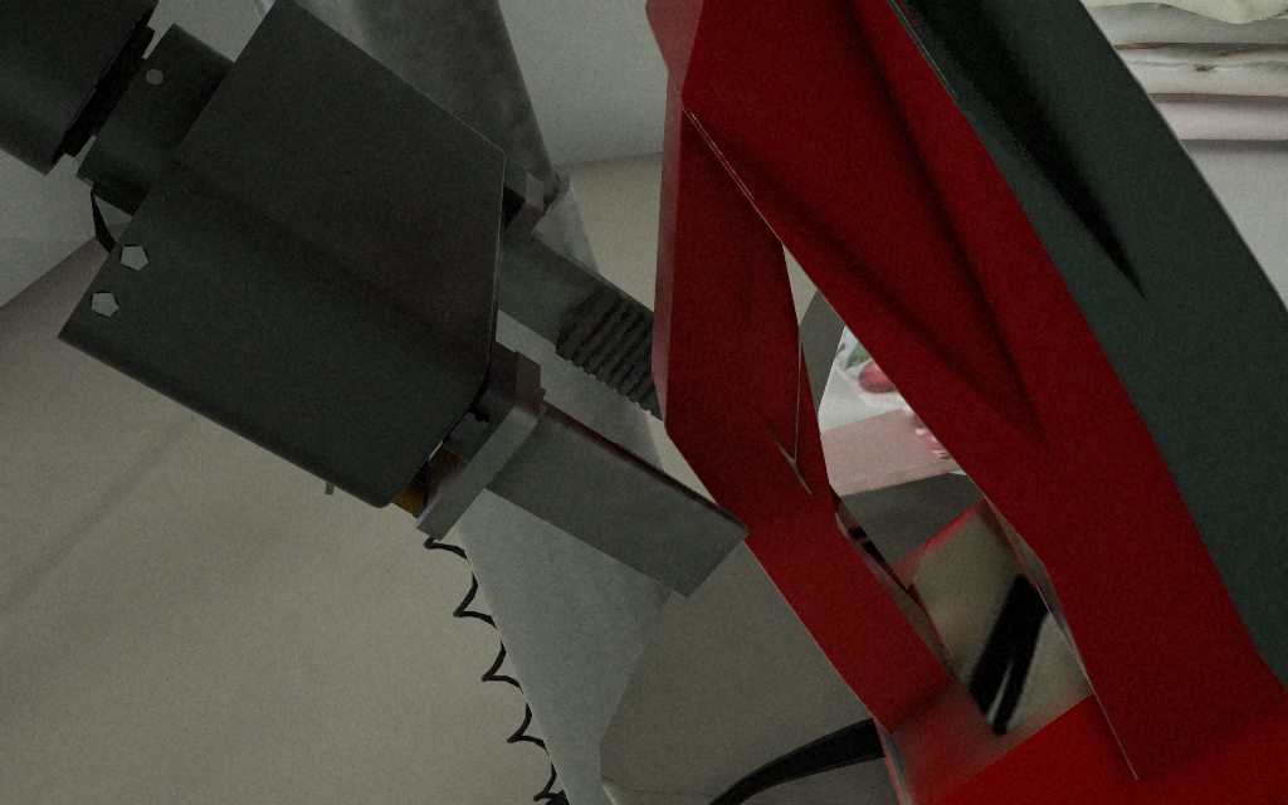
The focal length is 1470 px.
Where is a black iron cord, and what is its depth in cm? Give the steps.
Pixel: (835, 745)
Opposite edges: (727, 787), (879, 736)
Size in the image = √((879 − 727)² + (787 − 736)²) = 160 px
True size ≈ 4.9 cm
Distance from the camera = focal length × true size / size in the image = 1470 × 4.9 / 160 = 45.0 cm
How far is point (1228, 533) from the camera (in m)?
0.35
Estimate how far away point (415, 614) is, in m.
2.13
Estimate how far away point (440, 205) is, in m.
0.35
